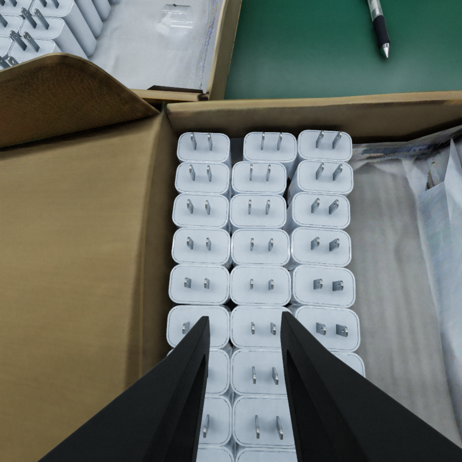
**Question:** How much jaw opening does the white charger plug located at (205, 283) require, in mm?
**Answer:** Best guess: 27 mm.

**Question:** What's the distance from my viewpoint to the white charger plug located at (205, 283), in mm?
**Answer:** The depth is 162 mm.

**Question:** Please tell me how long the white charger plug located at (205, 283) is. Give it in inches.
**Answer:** I make the white charger plug located at (205, 283) about 1.6 in.

